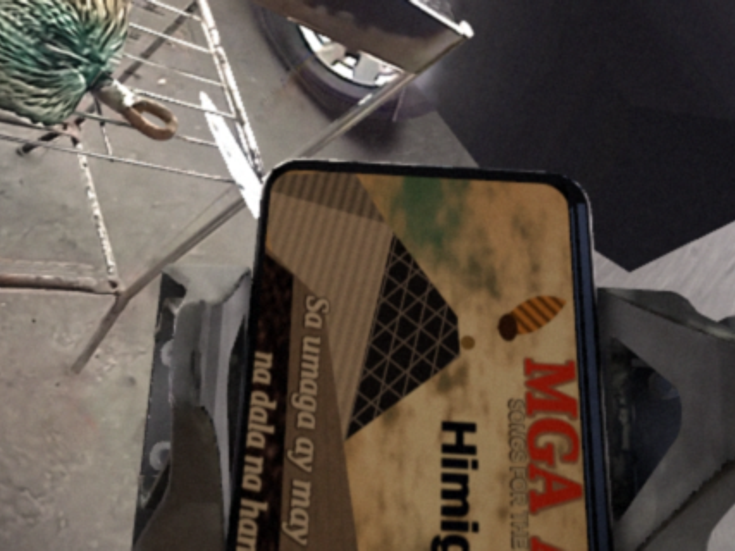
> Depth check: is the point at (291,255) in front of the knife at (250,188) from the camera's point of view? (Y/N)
Y.
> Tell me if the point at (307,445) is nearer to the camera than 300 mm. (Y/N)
Y.
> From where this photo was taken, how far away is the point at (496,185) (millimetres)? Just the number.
175
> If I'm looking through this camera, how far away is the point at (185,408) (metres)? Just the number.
0.101
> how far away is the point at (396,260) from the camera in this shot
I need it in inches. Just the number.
6.6
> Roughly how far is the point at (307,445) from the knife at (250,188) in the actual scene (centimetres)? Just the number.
71.8
